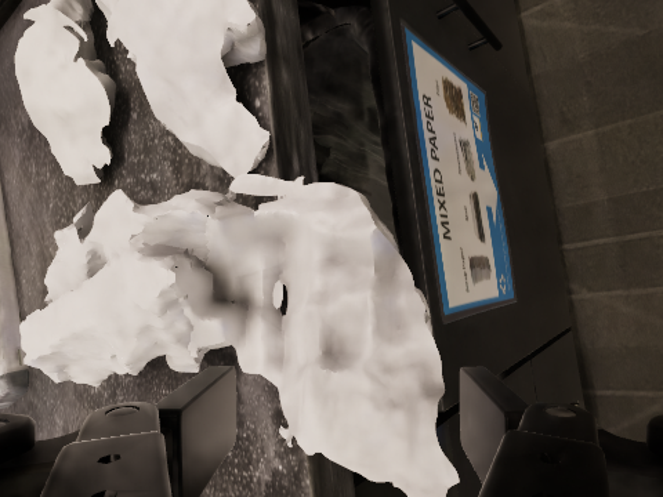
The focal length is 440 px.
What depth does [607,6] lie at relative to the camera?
87.1 centimetres

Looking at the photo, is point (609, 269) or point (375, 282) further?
point (609, 269)

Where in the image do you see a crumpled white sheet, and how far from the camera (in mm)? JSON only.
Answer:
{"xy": [180, 37], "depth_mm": 224}

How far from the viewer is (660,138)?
0.810 metres

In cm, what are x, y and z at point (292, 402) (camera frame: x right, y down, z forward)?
(-1.7, 6.9, 19.9)

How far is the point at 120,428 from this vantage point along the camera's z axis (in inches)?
2.78

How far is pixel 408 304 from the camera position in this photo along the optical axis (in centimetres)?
15.8

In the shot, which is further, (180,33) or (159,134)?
(159,134)

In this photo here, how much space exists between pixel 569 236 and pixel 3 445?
1.012m

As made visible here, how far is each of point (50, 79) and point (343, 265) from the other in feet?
0.921

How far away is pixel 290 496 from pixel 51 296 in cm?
17.2

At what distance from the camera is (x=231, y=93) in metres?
0.237

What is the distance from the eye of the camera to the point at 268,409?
237 millimetres

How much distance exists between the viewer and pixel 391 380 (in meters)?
0.154

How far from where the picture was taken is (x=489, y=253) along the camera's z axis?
0.506 metres

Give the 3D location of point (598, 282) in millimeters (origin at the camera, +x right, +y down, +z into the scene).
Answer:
(555, 70, 875)

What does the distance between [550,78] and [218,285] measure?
97.5 cm

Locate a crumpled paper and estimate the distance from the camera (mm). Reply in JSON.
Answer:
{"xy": [53, 86], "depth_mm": 324}

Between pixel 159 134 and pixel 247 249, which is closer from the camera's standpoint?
pixel 247 249
